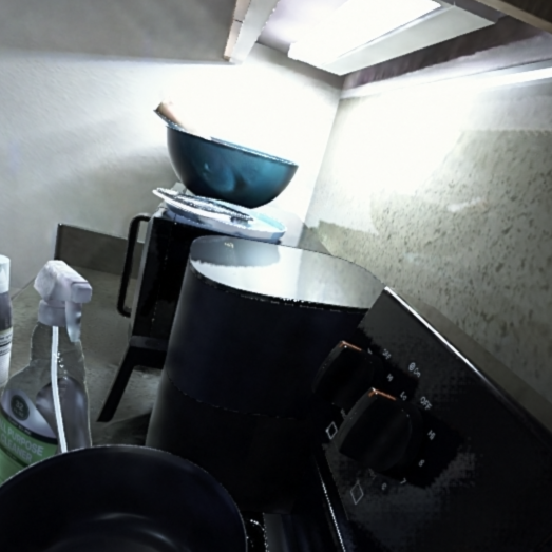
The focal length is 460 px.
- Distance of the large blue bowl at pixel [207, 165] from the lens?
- 91.4 centimetres or so.
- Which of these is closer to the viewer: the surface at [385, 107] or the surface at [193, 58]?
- It's the surface at [385, 107].
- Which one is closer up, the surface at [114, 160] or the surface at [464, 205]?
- The surface at [464, 205], it seems.
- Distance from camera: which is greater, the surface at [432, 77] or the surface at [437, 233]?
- The surface at [432, 77] sits farther back.
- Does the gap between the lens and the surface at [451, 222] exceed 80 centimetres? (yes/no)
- No
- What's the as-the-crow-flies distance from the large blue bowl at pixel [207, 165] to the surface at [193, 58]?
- 38.4 centimetres
